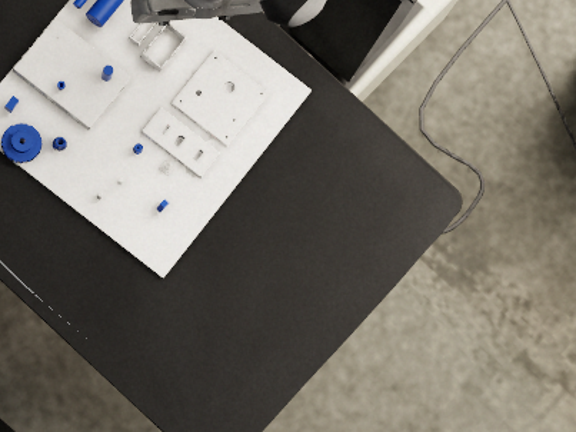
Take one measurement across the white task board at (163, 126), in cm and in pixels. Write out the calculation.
True span ≈ 38.1 cm
Edges: (43, 32), (237, 184)
Apparent span = √((237 − 43)² + (184 − 32)²) = 246 px
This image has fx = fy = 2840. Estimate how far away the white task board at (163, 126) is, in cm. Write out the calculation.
Distance from the camera = focal length × true span ÷ apparent span = 2840 × 38.1 ÷ 246 = 439.9 cm
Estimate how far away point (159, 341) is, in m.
4.306
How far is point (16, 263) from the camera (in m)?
4.307
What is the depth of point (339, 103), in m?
4.443
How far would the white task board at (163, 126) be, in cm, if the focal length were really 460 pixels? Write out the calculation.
Distance from the camera = focal length × true span ÷ apparent span = 460 × 38.1 ÷ 246 = 71.2 cm
